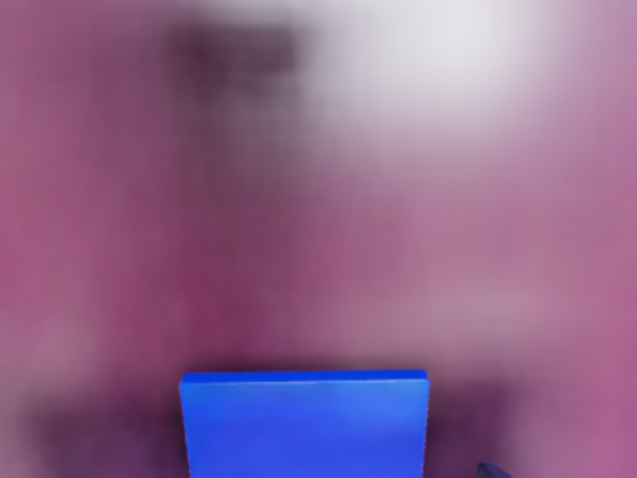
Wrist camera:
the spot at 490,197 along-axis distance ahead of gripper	0.6 cm
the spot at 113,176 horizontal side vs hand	Left
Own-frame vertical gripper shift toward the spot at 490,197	Up
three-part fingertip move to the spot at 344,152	0.5 cm right, 6.8 cm up and 0.5 cm forward
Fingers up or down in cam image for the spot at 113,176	Up
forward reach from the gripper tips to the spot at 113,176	0.5 cm
